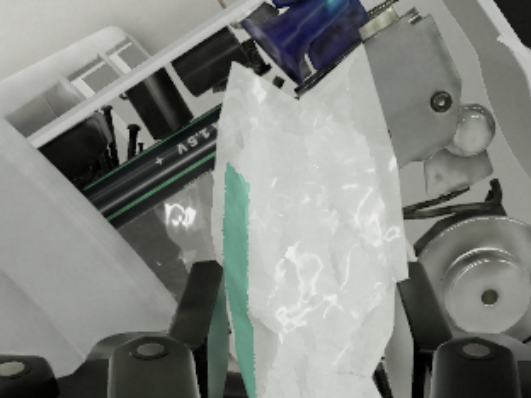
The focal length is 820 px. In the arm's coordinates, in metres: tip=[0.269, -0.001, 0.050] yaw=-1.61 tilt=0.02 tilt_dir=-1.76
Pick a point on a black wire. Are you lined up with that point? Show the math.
Black wire: pixel (497, 196)
Spot straight below the gripper: (298, 196)
Error right in the picture ≈ 0.056 m
Error up in the picture ≈ 0.001 m
Picture right, in the arm's axes = (cos(yaw), sin(yaw)) = (cos(-1.61), sin(-1.61)) = (-0.039, -0.999)
Picture up, in the arm's axes = (-sin(yaw), cos(yaw)) = (0.999, -0.039)
Move = error right · picture right + error up · picture up = 0.056 · (-0.039, -0.999) + 0.001 · (0.999, -0.039) = (-0.001, -0.056) m
New position = tip + move = (0.269, -0.001) + (-0.001, -0.056) = (0.268, -0.057) m
Length of the move = √((-0.001)² + (-0.056)²) = 0.056 m
Lined up (within 0.02 m)? 0.056 ≥ 0.02, so no
